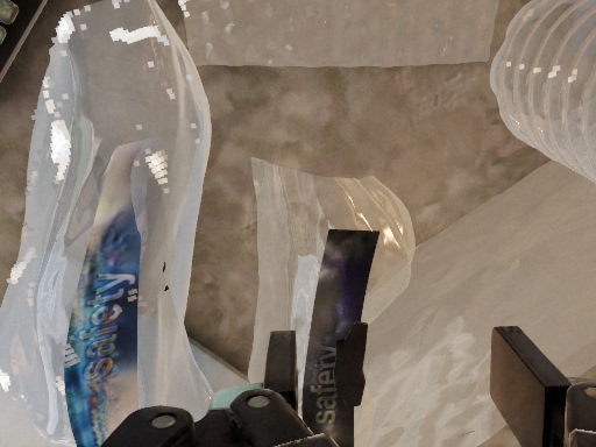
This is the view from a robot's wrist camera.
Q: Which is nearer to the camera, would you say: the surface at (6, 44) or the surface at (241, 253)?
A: the surface at (6, 44)
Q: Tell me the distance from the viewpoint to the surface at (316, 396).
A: approx. 8.8 inches
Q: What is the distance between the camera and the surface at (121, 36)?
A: approx. 6.3 inches
